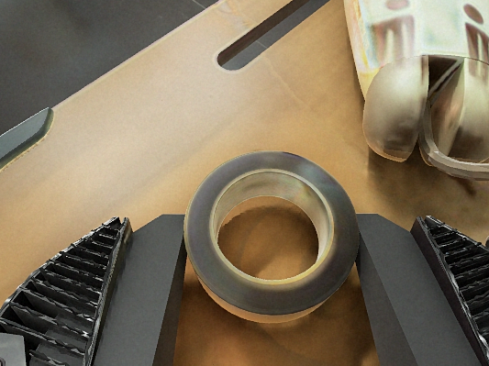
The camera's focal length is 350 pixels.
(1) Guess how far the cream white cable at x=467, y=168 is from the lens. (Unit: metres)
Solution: Approximately 0.111 metres
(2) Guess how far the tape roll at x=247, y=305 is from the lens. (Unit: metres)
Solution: Approximately 0.100 metres
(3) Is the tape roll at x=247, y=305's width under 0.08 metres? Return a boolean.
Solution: True
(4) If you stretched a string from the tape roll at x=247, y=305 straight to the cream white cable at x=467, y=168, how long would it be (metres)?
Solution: Approximately 0.081 metres
